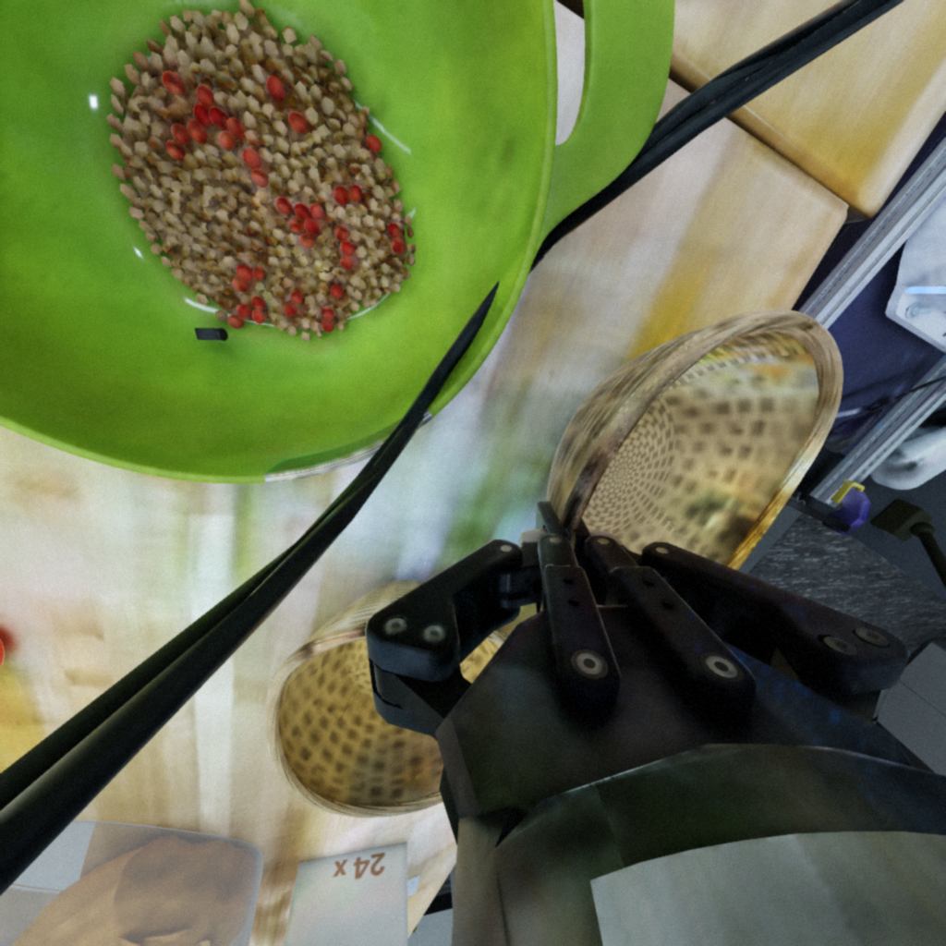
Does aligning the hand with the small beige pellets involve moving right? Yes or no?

no

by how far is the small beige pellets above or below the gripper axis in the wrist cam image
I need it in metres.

up: 0.149 meters

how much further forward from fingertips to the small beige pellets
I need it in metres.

0.006 meters

